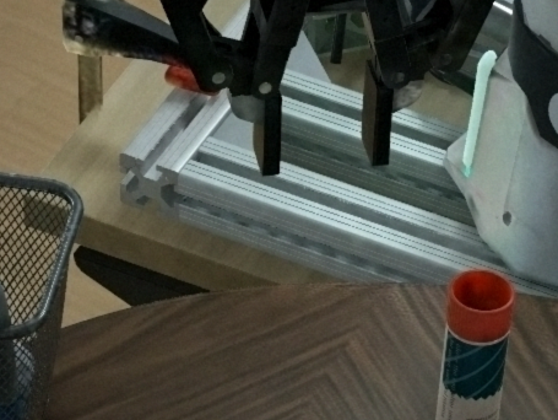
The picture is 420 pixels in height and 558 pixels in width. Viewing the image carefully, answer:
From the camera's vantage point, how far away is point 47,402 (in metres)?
1.36

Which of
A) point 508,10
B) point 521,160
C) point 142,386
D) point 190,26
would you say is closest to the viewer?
point 190,26

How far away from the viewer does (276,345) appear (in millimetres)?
1404

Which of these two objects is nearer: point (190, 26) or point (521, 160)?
point (190, 26)

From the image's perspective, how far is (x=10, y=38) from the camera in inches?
121.97

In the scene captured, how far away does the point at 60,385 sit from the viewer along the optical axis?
4.520 feet

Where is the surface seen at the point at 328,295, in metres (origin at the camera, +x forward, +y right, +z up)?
(1.432, 0.022, -0.039)

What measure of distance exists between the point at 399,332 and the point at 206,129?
1.266 feet

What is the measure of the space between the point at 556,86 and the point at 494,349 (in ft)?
1.16

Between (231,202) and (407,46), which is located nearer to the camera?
(407,46)

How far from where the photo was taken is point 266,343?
1.41 meters

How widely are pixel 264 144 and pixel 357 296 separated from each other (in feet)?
0.78

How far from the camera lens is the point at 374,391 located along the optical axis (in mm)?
1384

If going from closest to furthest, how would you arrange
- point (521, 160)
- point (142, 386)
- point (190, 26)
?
1. point (190, 26)
2. point (142, 386)
3. point (521, 160)

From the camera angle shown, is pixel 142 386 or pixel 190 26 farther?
pixel 142 386

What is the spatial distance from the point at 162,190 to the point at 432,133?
0.16m

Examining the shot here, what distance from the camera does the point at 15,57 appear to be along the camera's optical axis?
3.08 meters

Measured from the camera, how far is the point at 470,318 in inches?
50.14

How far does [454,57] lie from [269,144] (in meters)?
0.08

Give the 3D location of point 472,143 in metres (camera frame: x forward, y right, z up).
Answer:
(1.715, 0.106, 0.036)

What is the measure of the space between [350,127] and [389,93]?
22.64 inches

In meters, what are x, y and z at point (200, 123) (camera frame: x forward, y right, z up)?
(1.779, -0.044, 0.049)

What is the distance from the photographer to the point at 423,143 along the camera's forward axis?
1772mm
